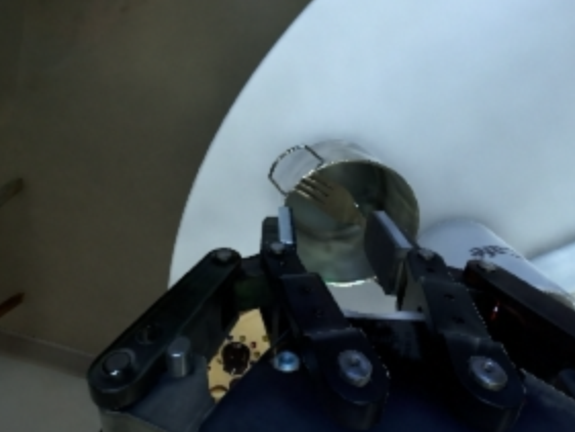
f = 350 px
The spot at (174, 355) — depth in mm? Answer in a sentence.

From where the picture was taken, the spot at (174, 355) is about 77 mm away.

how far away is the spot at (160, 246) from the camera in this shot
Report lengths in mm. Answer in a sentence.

The distance from the camera to the spot at (160, 246) is 1144 mm.

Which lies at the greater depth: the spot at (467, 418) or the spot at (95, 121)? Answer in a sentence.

Measured from the camera, the farther of the spot at (467, 418) and the spot at (95, 121) is the spot at (95, 121).

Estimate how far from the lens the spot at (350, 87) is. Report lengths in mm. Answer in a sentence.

The distance between the lens and the spot at (350, 87) is 262 mm.

